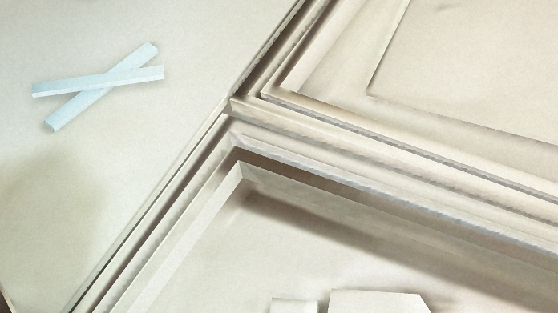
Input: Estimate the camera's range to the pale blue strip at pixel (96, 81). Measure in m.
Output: 1.33
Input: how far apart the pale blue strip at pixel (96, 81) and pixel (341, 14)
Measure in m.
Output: 0.23
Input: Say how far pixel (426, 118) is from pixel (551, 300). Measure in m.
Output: 0.22
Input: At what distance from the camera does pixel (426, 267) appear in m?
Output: 1.20
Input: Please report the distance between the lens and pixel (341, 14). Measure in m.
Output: 1.38
